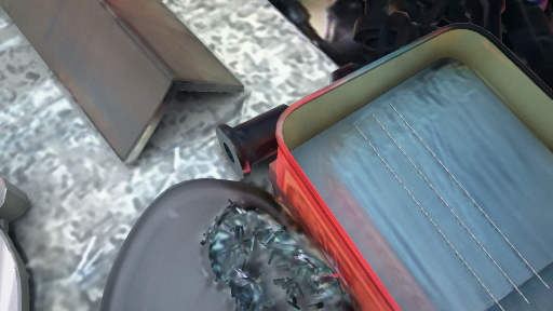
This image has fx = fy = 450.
For this image, determine the depth of the grey metal bar at (156, 59).
(1) 7.4 inches (2) 5.1 inches

(1) 7.4 inches

If I'm looking through this camera, how far away is the red tin at (511, 73)?
(1) 17.1 inches (2) 11.1 inches (3) 4.7 inches (4) 7.3 inches

(4) 7.3 inches

How far apart are the red tin at (511, 73) and the grey metal bar at (156, 59) in real space, point to point?
(1) 3.9 inches (2) 1.8 inches (3) 5.8 inches (4) 2.7 inches

(3) 5.8 inches

The black plastic tube at (244, 147) — depth?
(1) 7.4 inches (2) 15.2 inches

(1) 7.4 inches

How distant is the black plastic tube at (244, 147) from the surface at (499, 23)?
(1) 2.6 inches (2) 5.4 inches

(2) 5.4 inches

Work out how far the surface at (5, 227) is from the surface at (167, 98).
(1) 1.8 inches (2) 3.3 inches

(2) 3.3 inches

Tell me how far into the scene the surface at (5, 227) sits, measured from the camera.
(1) 15.7 inches (2) 7.3 inches (3) 33.8 inches (4) 72.8 inches

(2) 7.3 inches

